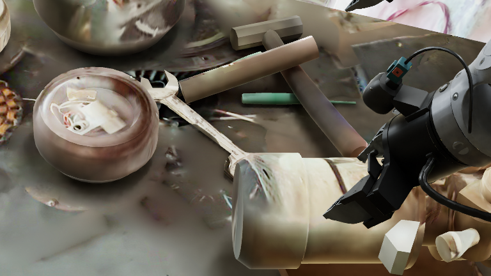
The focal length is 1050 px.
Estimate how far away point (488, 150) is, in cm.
83.5
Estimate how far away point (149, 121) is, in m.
1.319
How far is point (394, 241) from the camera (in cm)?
109.6
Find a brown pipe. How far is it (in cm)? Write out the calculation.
Pixel: (245, 67)
Edges: (182, 92), (316, 46)
Size in the image = sqrt((316 - 182)^2 + (92 - 46)^2) = 142 px
True size ≈ 19.8 cm
Distance = focal length * true size / size in the image = 1050 * 19.8 / 142 = 146.4 cm
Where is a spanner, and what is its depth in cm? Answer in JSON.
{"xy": [171, 87], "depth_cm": 146.4}
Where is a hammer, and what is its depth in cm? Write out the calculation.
Pixel: (338, 133)
Edges: (312, 119), (331, 103)
Size in the image = sqrt((331 - 312)^2 + (119 - 103)^2) = 25 px
True size ≈ 3.3 cm
Distance = focal length * true size / size in the image = 1050 * 3.3 / 25 = 138.6 cm
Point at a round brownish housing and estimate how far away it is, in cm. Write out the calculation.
Pixel: (88, 133)
Edges: (33, 125), (158, 125)
Size in the image = 158 - 33 = 125 px
True size ≈ 15.6 cm
Distance = focal length * true size / size in the image = 1050 * 15.6 / 125 = 131.0 cm
